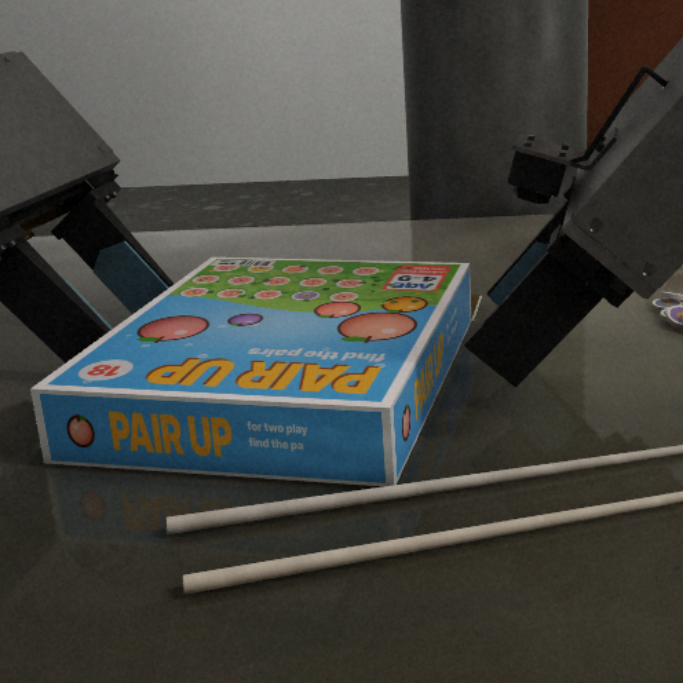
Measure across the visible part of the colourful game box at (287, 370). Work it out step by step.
True span ≈ 16.8 cm
Opposite edges: (62, 365), (445, 374)
Span in the image = √((445 − 62)² + (374 − 365)²) = 383 px
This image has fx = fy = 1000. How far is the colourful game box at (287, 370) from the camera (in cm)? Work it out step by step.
Depth = focal length × true span ÷ span in the image = 1000 × 16.8 ÷ 383 = 43.9 cm
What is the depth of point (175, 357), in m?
0.43
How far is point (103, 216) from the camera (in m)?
0.55
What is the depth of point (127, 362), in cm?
42.9
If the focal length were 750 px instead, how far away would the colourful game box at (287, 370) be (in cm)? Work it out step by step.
Depth = focal length × true span ÷ span in the image = 750 × 16.8 ÷ 383 = 32.9 cm
